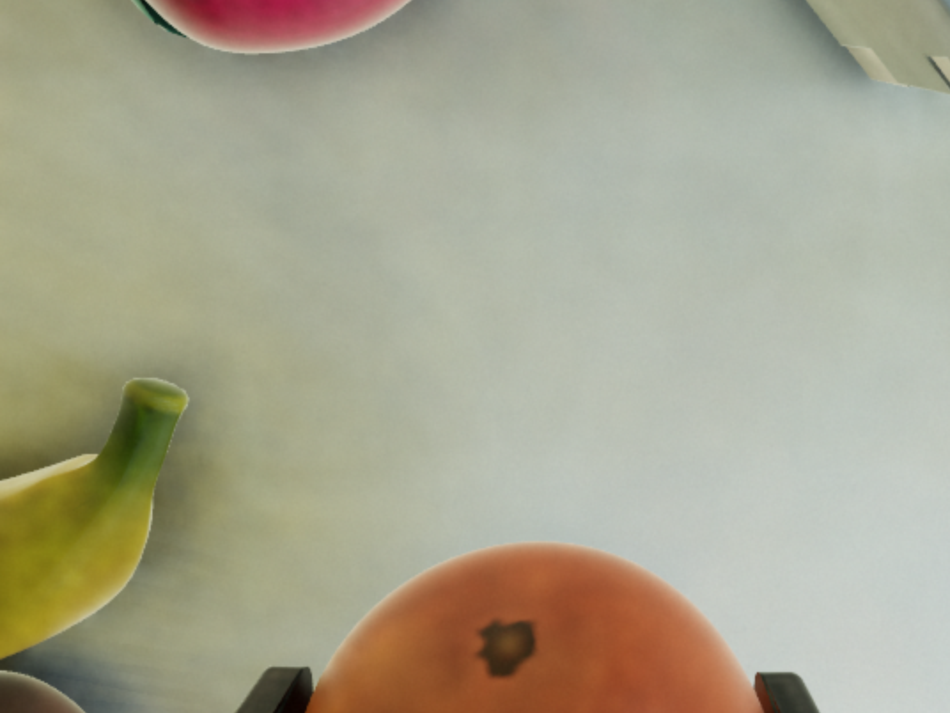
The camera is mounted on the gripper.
Operator: Estimate the gripper-frame move that brings the fingertips to the yellow banana near [57, 556].
Robot: left: 8.6 cm; up: 2.0 cm; forward: 1.5 cm
